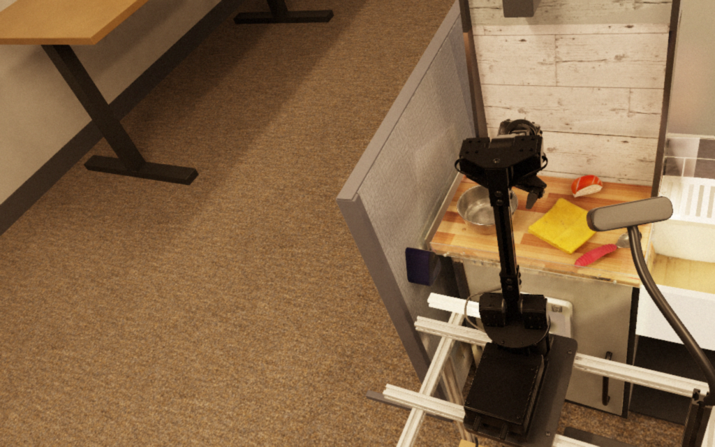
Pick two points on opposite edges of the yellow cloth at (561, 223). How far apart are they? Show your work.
True size ≈ 10.1 cm
Endpoints: (544, 214), (589, 239)
Apparent size = √((589 - 544)² + (239 - 214)²) = 51 px
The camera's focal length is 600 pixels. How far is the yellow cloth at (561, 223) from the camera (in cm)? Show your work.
Depth = focal length × true size / apparent size = 600 × 10.1 / 51 = 118.8 cm
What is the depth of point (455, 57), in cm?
134.8
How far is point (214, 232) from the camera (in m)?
2.277
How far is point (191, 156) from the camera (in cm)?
268.9
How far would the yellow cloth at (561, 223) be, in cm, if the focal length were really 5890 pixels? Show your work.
Depth = focal length × true size / apparent size = 5890 × 10.1 / 51 = 1166.5 cm
